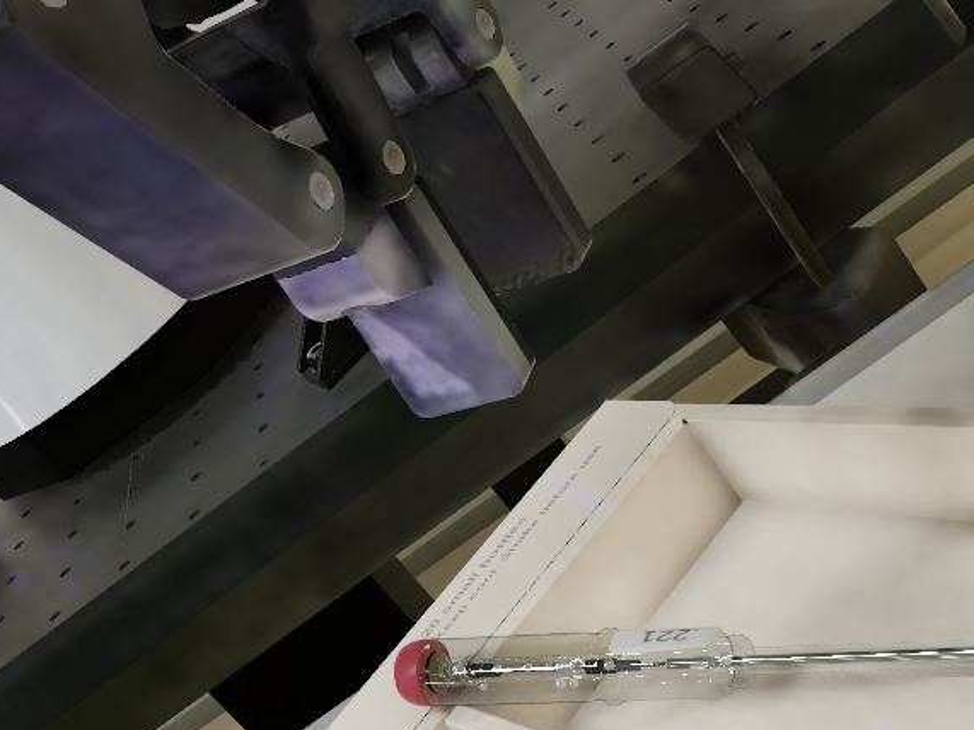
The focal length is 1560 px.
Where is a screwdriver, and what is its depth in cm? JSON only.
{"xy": [647, 662], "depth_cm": 30.3}
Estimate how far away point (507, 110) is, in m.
0.259
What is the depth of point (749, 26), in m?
0.523
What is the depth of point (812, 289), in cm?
47.1
